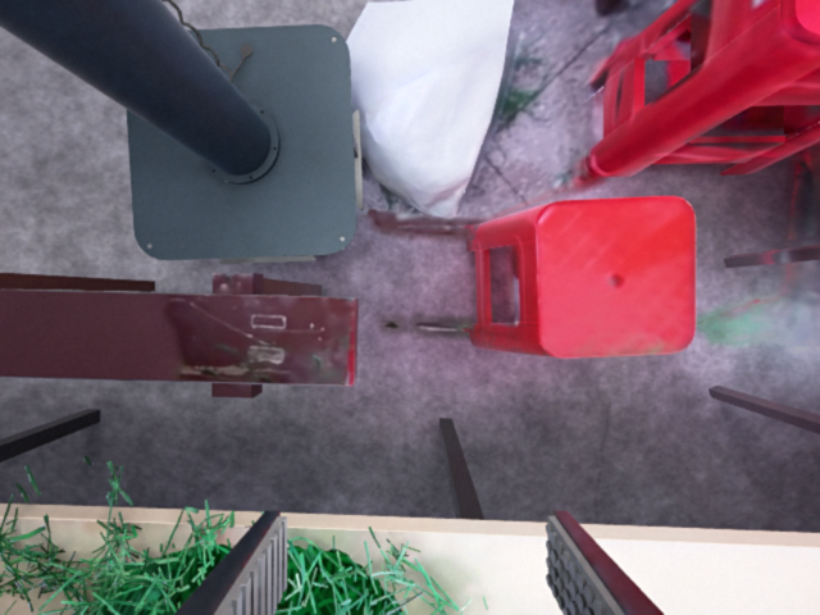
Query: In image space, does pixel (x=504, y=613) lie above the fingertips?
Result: No.
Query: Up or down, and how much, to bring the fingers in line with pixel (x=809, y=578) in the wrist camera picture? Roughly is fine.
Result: Nudge it 0.15 m down.
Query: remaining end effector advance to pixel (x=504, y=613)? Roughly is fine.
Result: 0.17 m ahead.
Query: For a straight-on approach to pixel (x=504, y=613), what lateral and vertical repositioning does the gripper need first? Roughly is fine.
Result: 0.08 m right and 0.18 m down.
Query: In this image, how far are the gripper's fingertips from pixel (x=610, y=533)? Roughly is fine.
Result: Roughly 0.27 m.
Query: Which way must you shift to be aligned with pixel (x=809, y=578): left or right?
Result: I'm going with right.
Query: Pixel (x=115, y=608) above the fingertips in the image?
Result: No.
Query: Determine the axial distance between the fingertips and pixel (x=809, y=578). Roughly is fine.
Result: Roughly 0.17 m ahead of the tips.
